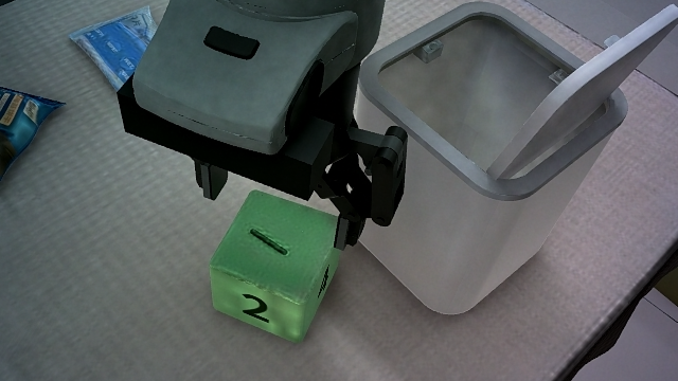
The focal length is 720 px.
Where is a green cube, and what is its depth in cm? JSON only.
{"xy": [268, 266], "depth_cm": 48.3}
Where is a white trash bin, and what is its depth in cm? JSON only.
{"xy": [496, 202], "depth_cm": 41.8}
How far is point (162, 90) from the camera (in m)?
0.28
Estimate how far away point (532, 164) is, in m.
0.57
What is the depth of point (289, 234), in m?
0.50
